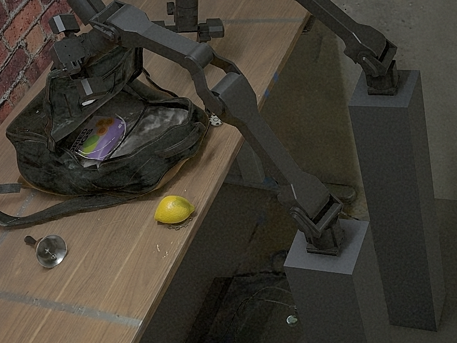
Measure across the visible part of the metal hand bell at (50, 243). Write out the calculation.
True span ~ 6.7 cm
Edge pixels: (36, 254), (61, 236)
Span in the image = sqrt((61 - 36)**2 + (254 - 236)**2) = 31 px
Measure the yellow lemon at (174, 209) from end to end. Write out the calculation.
True span ~ 8.3 cm
Edge pixels: (156, 209), (194, 209)
Span in the image = 194 - 156 = 38 px
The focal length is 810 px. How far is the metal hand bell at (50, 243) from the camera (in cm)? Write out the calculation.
Depth = focal length * true span / span in the image = 810 * 6.7 / 31 = 175.1 cm
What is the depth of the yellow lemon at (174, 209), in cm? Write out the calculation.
Depth = focal length * true span / span in the image = 810 * 8.3 / 38 = 176.9 cm
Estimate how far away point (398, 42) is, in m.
2.427
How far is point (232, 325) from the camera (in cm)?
261.6
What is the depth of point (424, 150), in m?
2.063
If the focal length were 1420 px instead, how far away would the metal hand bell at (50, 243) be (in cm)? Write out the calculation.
Depth = focal length * true span / span in the image = 1420 * 6.7 / 31 = 306.9 cm
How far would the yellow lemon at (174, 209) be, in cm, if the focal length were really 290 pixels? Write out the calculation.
Depth = focal length * true span / span in the image = 290 * 8.3 / 38 = 63.3 cm
